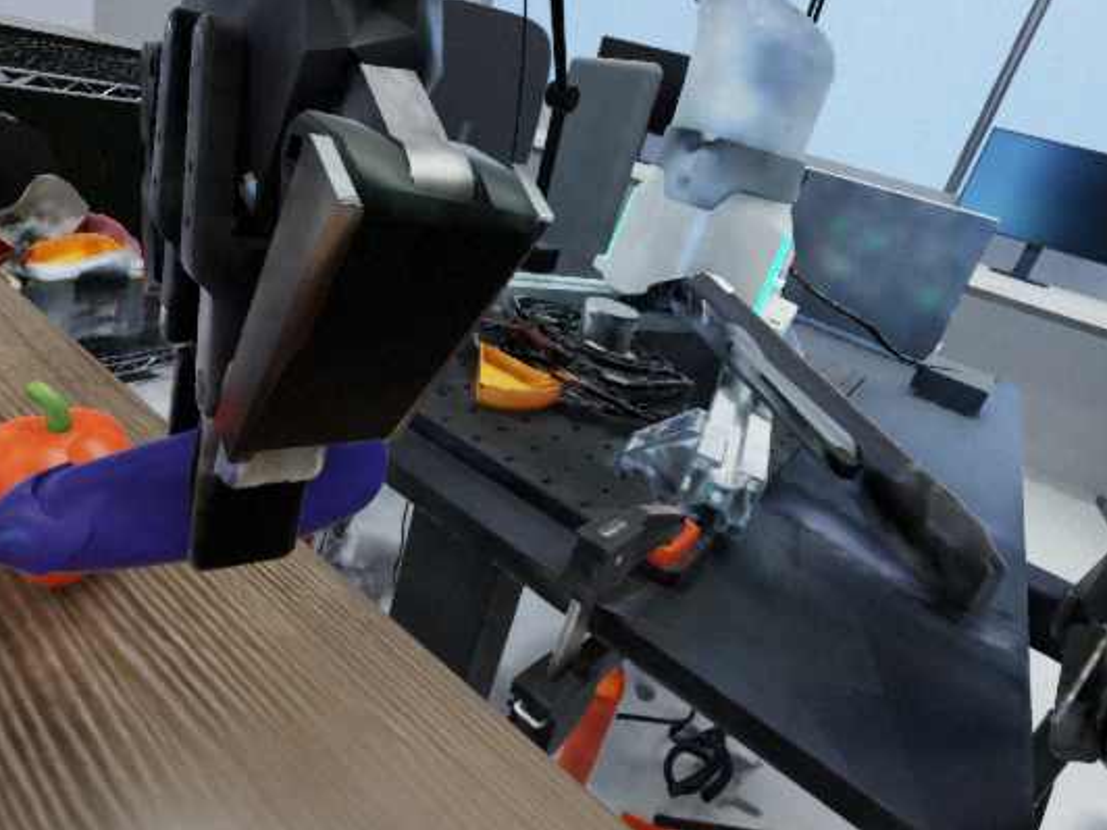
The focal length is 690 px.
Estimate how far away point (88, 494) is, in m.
0.134
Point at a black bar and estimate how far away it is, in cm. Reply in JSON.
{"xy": [927, 537], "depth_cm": 38.3}
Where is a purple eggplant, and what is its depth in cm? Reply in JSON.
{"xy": [75, 519], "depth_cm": 13.2}
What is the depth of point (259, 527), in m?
0.147
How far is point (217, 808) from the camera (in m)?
0.197
